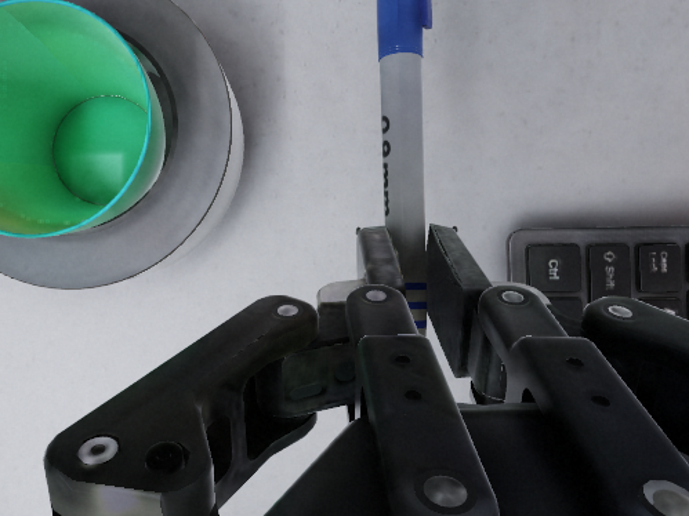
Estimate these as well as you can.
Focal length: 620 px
Q1. relative position of the green cup wrt fingertips in gripper coords
Answer in meters. Use signs: + is right and down and forward.
A1. [-0.141, -0.015, +0.095]

